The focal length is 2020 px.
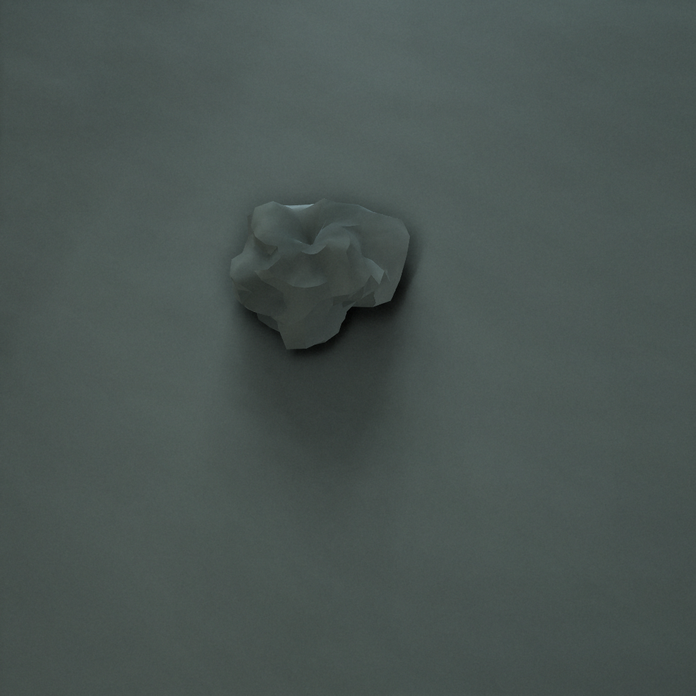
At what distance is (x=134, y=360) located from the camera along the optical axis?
0.49 m

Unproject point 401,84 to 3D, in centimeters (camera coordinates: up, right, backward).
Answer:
(7.1, 1.4, -54.1)

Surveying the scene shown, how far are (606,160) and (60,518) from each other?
168 mm

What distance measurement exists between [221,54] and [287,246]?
0.09 m

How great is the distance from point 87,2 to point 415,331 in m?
0.15

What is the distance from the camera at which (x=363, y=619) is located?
45.0 cm

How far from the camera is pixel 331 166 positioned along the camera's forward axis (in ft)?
1.73

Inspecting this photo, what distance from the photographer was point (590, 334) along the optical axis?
1.606 feet

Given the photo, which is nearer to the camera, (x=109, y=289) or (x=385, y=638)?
(x=385, y=638)

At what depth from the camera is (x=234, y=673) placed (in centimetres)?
44.4

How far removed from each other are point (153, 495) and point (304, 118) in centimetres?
12.0

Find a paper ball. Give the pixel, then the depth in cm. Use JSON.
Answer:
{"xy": [304, 249], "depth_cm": 48.8}

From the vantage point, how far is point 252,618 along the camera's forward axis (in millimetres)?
452

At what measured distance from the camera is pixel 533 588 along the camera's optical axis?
45.1cm

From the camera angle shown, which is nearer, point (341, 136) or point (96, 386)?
point (96, 386)

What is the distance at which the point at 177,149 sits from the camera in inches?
21.01

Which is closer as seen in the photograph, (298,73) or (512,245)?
(512,245)

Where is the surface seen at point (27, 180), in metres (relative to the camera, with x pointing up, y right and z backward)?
(0.044, -0.084, -0.531)
